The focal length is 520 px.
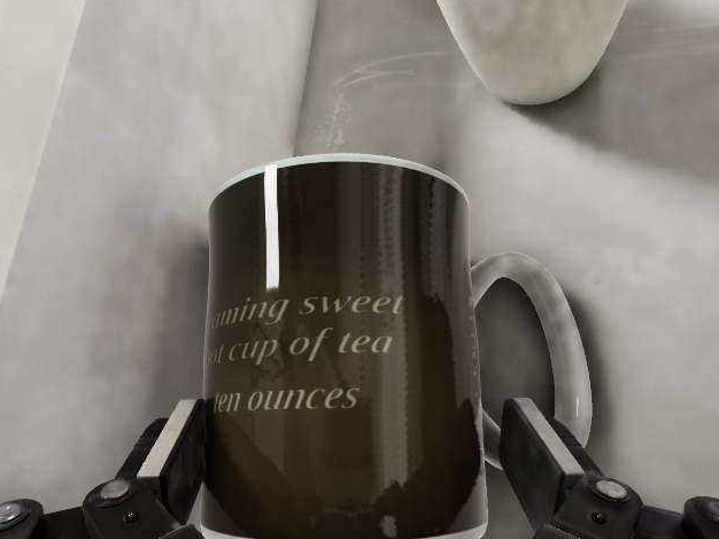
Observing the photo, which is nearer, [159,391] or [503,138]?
[159,391]

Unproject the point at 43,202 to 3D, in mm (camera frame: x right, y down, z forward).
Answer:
(-80, -17, 127)

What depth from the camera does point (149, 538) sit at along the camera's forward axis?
0.289ft

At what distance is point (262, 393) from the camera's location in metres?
0.126

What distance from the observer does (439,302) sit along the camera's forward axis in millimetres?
139

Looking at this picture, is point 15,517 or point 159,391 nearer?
point 15,517

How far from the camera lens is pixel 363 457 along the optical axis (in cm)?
11.9

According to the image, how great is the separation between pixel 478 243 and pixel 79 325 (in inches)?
5.74

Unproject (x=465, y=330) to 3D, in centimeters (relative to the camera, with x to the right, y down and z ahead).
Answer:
(3.0, 1.7, 14.6)

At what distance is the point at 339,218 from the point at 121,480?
3.10 inches

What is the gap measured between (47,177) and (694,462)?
20.6cm

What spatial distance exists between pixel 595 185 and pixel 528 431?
0.112 metres

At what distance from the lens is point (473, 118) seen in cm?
22.7

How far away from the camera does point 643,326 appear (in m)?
0.182

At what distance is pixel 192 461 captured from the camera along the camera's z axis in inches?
5.09

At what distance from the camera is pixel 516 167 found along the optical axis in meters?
0.214

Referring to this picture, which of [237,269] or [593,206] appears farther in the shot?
[593,206]

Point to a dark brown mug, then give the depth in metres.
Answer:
[377, 353], 0.126 metres
